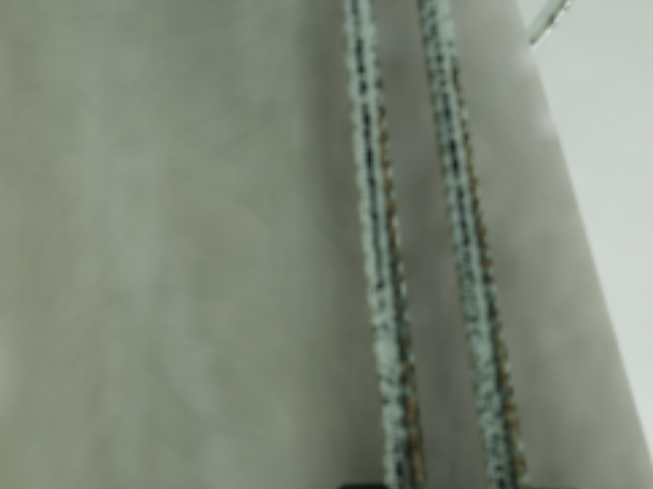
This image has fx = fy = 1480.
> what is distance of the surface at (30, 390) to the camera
Approximately 207 millimetres
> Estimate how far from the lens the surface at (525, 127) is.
Approximately 251 millimetres
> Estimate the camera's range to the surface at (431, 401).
Approximately 195 millimetres
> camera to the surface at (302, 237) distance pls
Approximately 209 millimetres
